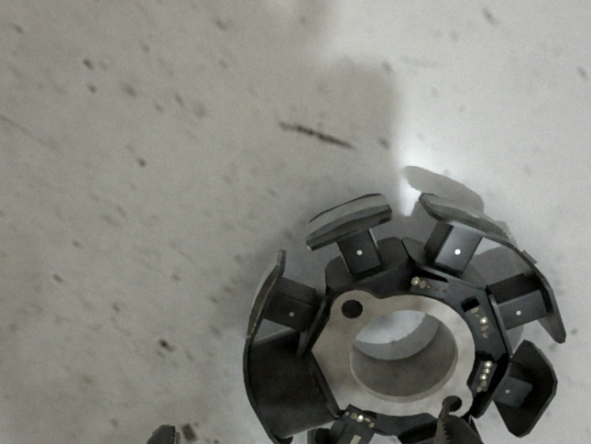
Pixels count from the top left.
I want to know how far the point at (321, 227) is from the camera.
About 125 millimeters.
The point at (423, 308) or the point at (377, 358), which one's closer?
The point at (423, 308).
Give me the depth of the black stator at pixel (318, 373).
About 136 millimeters.
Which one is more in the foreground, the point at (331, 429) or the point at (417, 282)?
The point at (417, 282).
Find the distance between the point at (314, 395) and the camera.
About 133 millimeters.
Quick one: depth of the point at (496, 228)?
About 124 millimeters.
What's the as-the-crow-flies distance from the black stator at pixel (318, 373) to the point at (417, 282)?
About 38 millimeters.
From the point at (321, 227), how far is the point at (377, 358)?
About 56 millimeters.
